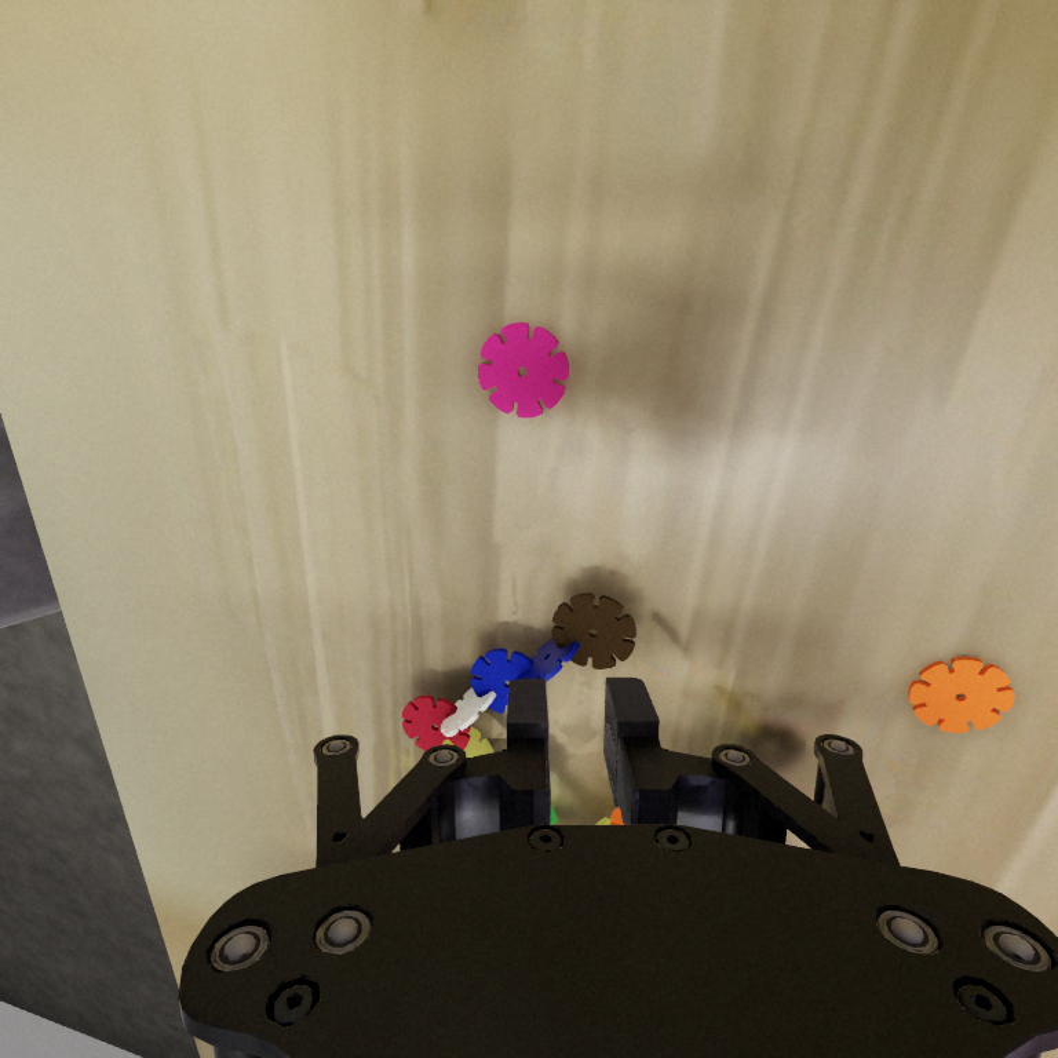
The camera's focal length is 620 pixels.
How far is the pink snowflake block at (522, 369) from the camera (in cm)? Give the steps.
Real span ≈ 2.6 cm
Opposite edges: (501, 331), (539, 399)
Span in pixels = √((539 − 501)² + (399 − 331)²) = 78 px
Distance from the camera = focal length × real span / span in pixels = 620 × 2.6 / 78 = 20.7 cm
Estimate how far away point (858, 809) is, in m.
0.090
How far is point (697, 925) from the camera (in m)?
0.066
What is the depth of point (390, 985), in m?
0.059
